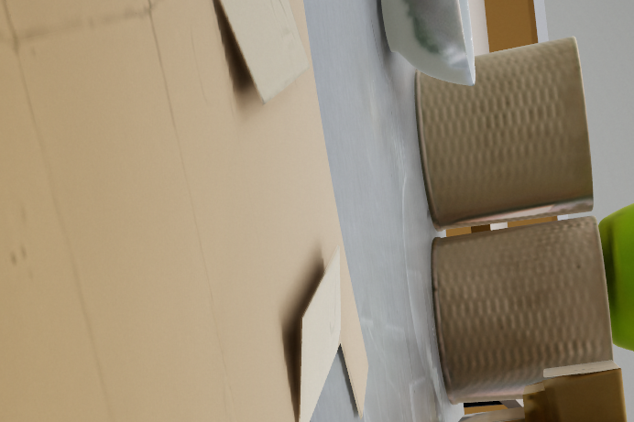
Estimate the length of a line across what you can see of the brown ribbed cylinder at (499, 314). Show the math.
Actual span ≈ 11.1 cm
Opposite edges: (435, 324), (608, 299)
Span in pixels = sqrt((608 - 435)^2 + (324 - 299)^2) = 175 px
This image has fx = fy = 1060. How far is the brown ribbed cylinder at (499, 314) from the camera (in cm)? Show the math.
Depth = focal length * actual span / span in pixels = 1060 * 11.1 / 175 = 67.2 cm
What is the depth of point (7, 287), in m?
0.156
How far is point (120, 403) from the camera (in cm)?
19.1
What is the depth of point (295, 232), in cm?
34.1
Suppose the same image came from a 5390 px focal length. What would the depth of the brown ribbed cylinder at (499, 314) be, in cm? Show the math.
Depth = focal length * actual span / span in pixels = 5390 * 11.1 / 175 = 341.9 cm
